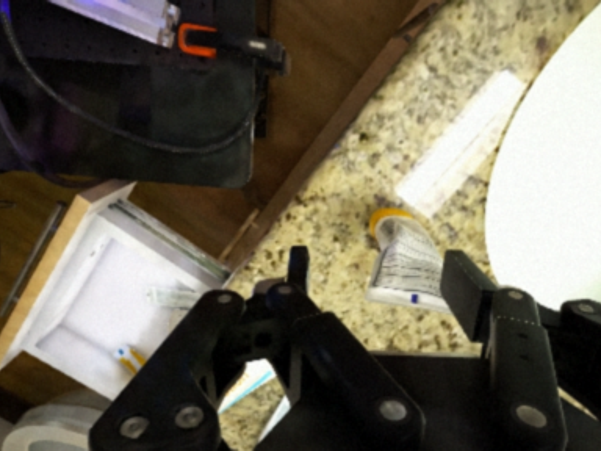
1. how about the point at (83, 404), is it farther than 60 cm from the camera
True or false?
True.
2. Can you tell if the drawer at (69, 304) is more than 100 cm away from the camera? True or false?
False.
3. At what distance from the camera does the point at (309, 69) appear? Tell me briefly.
109.0 cm.
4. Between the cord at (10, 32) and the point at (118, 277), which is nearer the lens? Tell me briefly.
Looks like the cord at (10, 32).
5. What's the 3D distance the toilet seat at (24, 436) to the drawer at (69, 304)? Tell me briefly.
Around 80.2 cm.
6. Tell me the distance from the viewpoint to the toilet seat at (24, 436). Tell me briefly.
About 105.1 cm.
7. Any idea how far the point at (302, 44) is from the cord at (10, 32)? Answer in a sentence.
That's roughly 83.7 cm.
